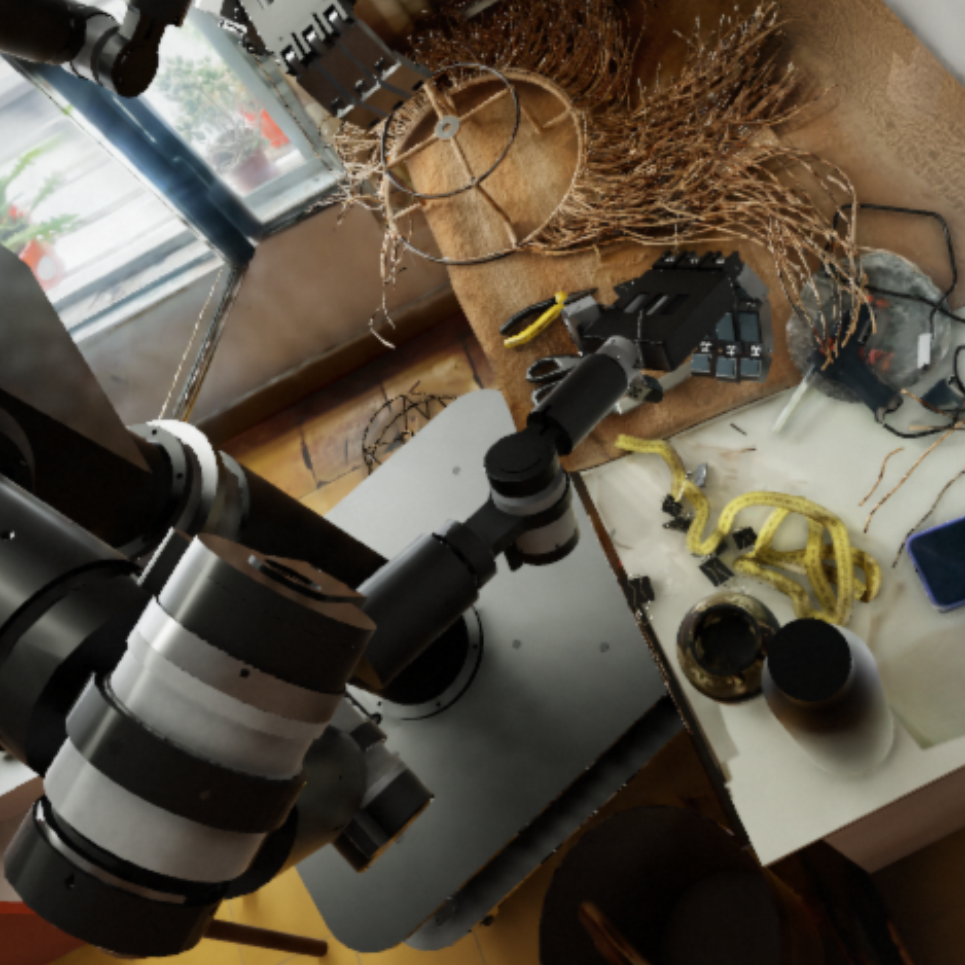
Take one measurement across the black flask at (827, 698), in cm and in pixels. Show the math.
Real span ≈ 8.4 cm
Opposite edges: (788, 730), (874, 660)
Span in pixels = √((874 − 788)² + (730 − 660)²) = 111 px
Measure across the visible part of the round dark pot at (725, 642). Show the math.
Real span ≈ 9.8 cm
Opposite edges: (713, 699), (737, 593)
Span in pixels = √((737 − 713)² + (699 − 593)²) = 109 px
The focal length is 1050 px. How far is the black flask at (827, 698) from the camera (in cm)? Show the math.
Depth = focal length × real span ÷ span in pixels = 1050 × 8.4 ÷ 111 = 79.5 cm
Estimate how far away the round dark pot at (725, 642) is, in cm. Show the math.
Depth = focal length × real span ÷ span in pixels = 1050 × 9.8 ÷ 109 = 94.4 cm
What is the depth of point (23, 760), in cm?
46.0
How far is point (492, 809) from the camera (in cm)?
133.1
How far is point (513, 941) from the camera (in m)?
1.64
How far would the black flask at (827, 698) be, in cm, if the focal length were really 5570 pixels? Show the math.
Depth = focal length × real span ÷ span in pixels = 5570 × 8.4 ÷ 111 = 421.5 cm
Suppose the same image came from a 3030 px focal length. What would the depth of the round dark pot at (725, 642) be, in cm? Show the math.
Depth = focal length × real span ÷ span in pixels = 3030 × 9.8 ÷ 109 = 272.4 cm
